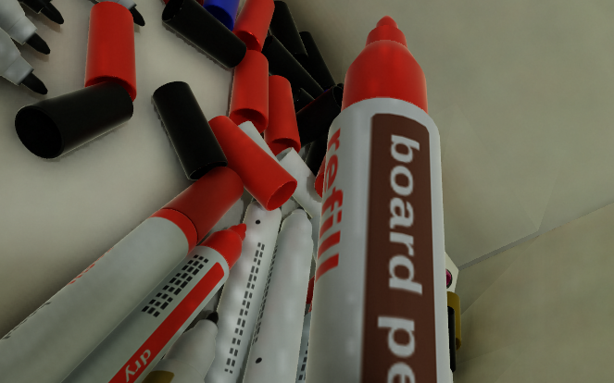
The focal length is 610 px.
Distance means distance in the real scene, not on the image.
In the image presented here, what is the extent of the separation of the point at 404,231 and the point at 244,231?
17.5 centimetres

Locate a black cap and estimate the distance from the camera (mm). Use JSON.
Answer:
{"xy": [207, 39], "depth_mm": 292}

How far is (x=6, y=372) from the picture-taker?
0.497ft

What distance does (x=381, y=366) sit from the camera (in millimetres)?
64

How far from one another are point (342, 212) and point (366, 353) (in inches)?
0.83

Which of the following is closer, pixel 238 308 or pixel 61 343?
pixel 61 343

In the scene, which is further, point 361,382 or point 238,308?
point 238,308

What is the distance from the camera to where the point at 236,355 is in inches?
8.19

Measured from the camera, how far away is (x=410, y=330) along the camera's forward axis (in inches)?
2.63

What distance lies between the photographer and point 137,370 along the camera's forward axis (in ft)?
0.582

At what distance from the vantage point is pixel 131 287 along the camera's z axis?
0.618 ft

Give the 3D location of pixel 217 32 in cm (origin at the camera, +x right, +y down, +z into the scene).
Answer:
(-3.8, -7.0, 29.3)

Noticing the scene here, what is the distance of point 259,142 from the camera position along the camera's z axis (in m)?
0.277

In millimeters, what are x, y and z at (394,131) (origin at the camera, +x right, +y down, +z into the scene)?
(13, -8, 86)

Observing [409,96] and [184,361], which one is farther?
[184,361]

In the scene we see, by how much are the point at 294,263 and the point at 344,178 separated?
0.166 m

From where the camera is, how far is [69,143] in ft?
0.670

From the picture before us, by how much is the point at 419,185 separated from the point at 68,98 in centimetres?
15.9
